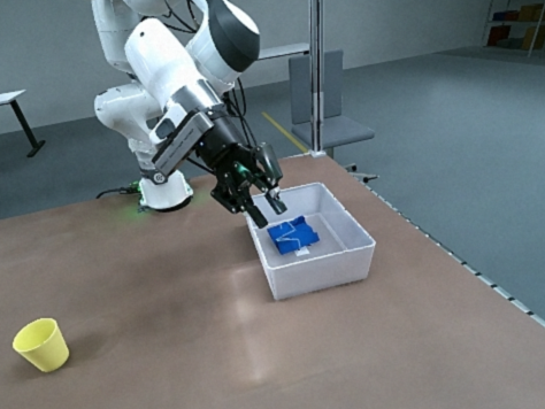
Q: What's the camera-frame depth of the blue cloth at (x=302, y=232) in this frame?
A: around 87.2 centimetres
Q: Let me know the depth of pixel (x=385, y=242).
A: around 86.5 centimetres
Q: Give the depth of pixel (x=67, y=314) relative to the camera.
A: around 73.0 centimetres
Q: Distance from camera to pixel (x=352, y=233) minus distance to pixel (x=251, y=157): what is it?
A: around 31.9 centimetres
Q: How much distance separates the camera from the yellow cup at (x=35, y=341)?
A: around 61.1 centimetres
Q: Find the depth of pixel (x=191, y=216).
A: around 106.5 centimetres
